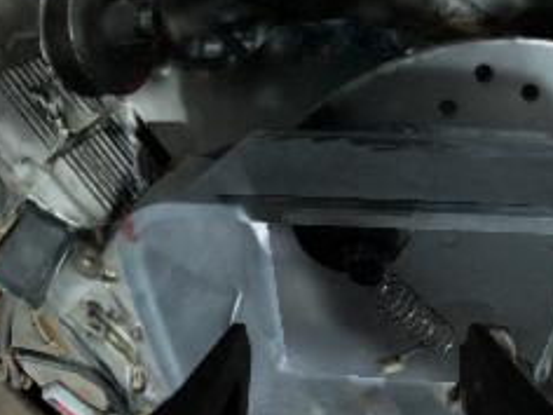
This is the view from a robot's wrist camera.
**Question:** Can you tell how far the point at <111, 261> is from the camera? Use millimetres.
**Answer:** 357 millimetres

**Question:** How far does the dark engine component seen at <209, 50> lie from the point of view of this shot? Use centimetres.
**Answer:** 36.2 centimetres

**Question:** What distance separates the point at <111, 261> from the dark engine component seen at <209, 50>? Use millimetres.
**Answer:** 176 millimetres

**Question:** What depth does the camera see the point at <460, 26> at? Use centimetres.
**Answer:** 33.5 centimetres

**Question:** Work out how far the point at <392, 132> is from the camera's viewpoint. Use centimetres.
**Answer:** 16.1 centimetres

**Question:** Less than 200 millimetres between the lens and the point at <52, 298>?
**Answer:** no

